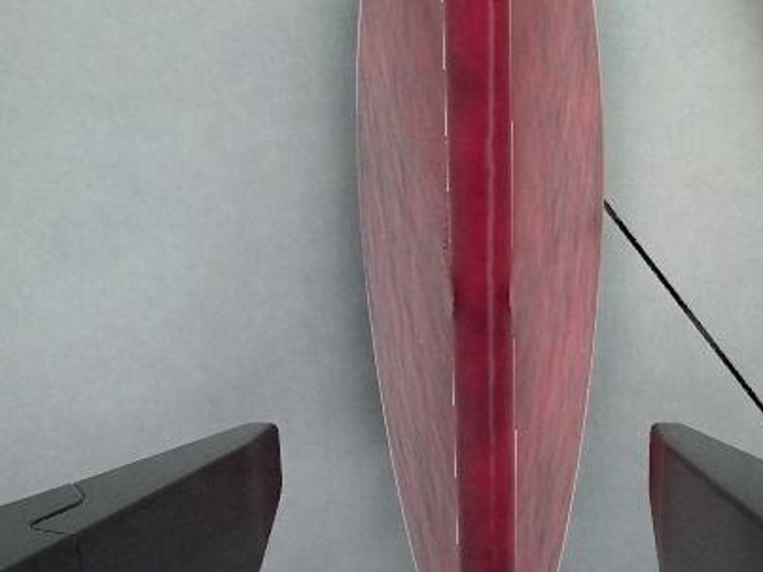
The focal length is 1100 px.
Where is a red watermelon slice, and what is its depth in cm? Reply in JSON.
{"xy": [451, 332], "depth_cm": 15.5}
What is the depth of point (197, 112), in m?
0.21
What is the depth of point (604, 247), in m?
0.21
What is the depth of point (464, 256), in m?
0.15
